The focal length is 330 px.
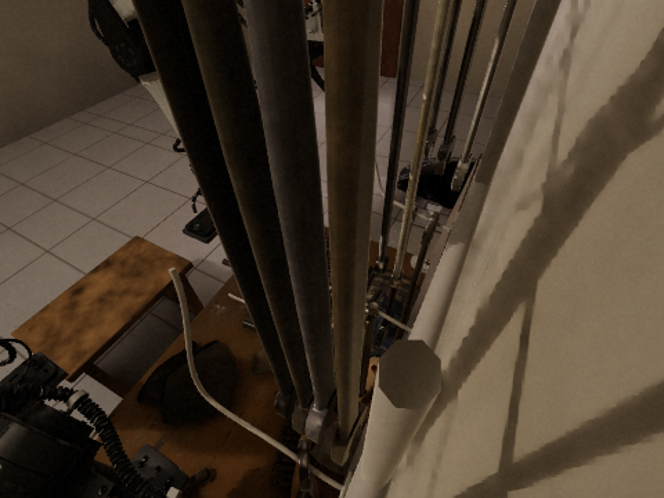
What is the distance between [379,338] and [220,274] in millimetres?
911

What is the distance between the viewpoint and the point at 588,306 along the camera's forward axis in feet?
0.133

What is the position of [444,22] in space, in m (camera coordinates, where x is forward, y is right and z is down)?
(0.145, 0.049, -0.099)

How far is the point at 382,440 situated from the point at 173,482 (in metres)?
0.407

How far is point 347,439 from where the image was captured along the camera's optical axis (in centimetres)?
13.8

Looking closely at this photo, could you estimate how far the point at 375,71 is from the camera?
0.125 feet

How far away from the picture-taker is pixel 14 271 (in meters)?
1.304

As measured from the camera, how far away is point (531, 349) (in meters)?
0.054

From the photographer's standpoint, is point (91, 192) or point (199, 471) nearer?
point (199, 471)

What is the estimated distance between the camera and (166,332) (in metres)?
1.097

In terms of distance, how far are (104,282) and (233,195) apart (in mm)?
1070

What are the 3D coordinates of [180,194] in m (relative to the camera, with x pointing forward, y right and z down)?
(1.613, -0.757, -0.273)

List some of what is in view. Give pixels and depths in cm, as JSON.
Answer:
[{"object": "wrench", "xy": [394, 155], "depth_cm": 20.1}, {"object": "spanner", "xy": [296, 137], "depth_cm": 4.6}, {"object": "wire grid rack", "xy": [389, 440], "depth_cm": 2.0}]

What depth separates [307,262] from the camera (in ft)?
0.211

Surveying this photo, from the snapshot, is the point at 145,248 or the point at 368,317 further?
the point at 145,248

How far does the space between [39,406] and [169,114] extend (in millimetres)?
577

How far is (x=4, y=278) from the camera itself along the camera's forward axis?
4.202ft

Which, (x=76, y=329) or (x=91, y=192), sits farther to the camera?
(x=91, y=192)
